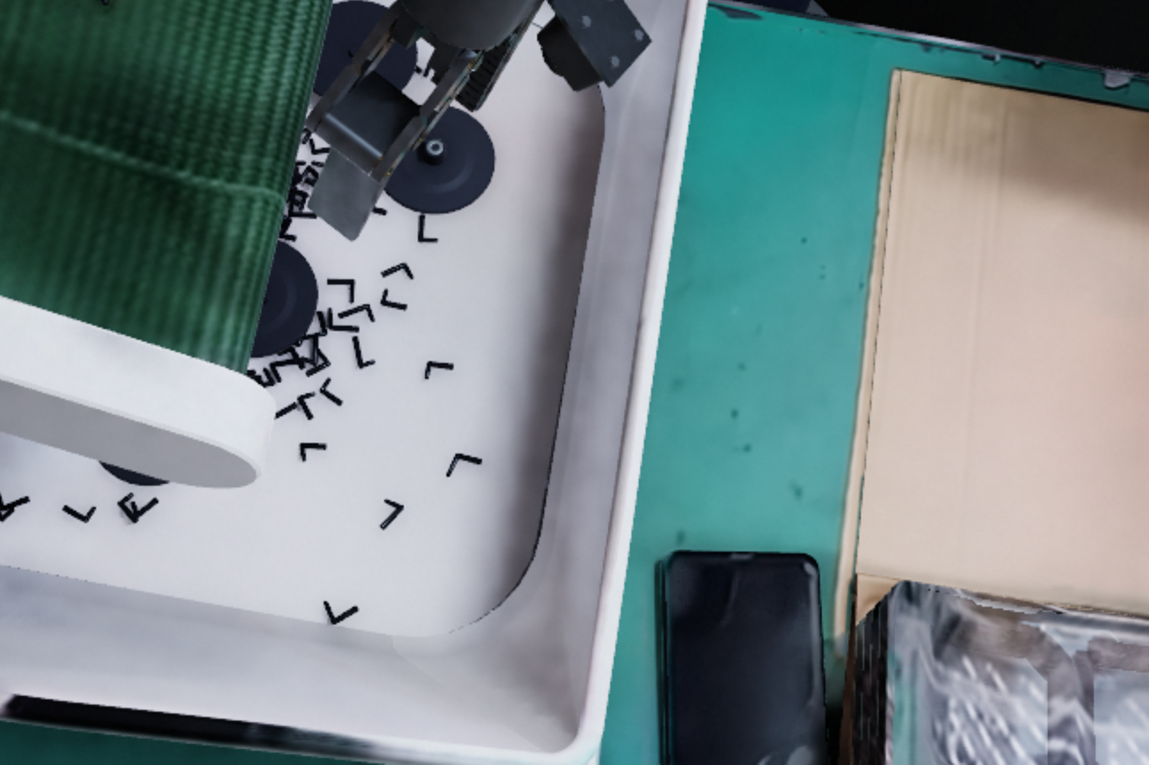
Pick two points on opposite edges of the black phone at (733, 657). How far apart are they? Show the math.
Real size ≈ 7.7 cm
Opposite edges: (661, 659), (823, 655)
Size in the image = √((823 − 661)² + (659 − 655)²) = 162 px
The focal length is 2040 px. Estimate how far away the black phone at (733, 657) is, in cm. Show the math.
Distance = focal length × real size ÷ size in the image = 2040 × 7.7 ÷ 162 = 97.0 cm
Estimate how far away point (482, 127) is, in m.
1.071
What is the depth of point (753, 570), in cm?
98.5
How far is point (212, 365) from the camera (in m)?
0.782
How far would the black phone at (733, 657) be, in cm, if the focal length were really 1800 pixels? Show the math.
Distance = focal length × real size ÷ size in the image = 1800 × 7.7 ÷ 162 = 85.6 cm
